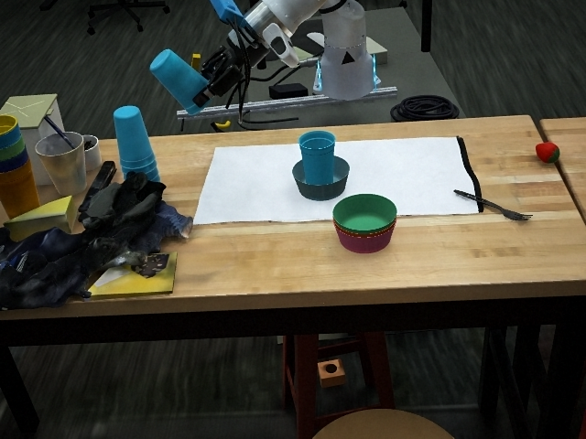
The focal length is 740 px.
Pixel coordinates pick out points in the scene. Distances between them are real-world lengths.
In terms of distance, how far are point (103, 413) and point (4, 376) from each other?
0.360m

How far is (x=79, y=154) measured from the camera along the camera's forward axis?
5.193 ft

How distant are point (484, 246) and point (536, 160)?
33.1 centimetres

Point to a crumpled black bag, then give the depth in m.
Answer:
(130,226), 1.426 m

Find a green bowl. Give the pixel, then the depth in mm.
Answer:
[367, 208], 1448 mm

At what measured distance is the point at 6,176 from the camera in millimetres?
1454

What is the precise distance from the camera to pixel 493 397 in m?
2.265

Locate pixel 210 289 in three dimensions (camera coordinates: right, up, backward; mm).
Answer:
(-150, -127, -1344)

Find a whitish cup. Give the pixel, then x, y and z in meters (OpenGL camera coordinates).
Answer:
[70, 176], at (-0.478, 0.093, -1.595)

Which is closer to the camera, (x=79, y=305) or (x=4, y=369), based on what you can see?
(x=79, y=305)

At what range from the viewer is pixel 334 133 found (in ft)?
5.810

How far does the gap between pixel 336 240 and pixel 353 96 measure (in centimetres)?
66.0

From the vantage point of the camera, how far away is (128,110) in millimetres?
1506

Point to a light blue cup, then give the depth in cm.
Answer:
[166,72], 135.5 cm

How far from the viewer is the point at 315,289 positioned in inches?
52.05

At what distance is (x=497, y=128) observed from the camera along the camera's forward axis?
172.9 centimetres

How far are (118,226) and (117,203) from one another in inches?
2.29

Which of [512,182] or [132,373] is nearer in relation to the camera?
[512,182]

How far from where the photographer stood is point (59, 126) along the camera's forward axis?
1730mm

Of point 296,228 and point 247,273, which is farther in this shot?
point 296,228

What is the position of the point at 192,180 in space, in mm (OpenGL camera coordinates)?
(-222, 86, -1648)
